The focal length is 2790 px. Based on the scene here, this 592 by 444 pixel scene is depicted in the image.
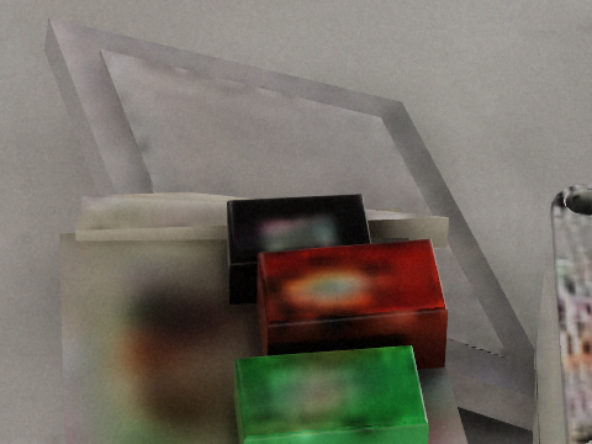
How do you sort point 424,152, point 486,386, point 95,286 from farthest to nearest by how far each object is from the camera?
point 424,152 > point 486,386 > point 95,286

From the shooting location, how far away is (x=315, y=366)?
408mm

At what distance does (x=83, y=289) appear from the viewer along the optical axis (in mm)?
435

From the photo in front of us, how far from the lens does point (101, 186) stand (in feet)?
1.68

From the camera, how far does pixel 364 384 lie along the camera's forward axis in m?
0.41

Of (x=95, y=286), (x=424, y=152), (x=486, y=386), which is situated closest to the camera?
(x=95, y=286)

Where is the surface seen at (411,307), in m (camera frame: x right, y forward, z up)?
(0.017, 0.415, -0.013)

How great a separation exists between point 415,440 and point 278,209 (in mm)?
56

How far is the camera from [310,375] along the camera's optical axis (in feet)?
1.33

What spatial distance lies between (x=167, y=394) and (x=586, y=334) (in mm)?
63

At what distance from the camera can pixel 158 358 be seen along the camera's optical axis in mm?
422

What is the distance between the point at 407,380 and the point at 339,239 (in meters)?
0.04

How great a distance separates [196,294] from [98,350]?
0.02m

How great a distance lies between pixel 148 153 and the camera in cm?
51.0

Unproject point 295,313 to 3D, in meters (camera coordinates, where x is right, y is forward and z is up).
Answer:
(0.000, 0.413, -0.014)

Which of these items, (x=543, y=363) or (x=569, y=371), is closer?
(x=569, y=371)

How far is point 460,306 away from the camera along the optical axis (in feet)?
1.65

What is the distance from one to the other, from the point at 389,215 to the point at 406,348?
0.138 feet

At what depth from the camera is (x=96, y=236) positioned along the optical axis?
44.5cm

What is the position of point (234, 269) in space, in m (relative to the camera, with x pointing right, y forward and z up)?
(-0.009, 0.430, -0.007)

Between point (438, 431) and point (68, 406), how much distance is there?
55 millimetres

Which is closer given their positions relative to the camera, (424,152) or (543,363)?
(543,363)
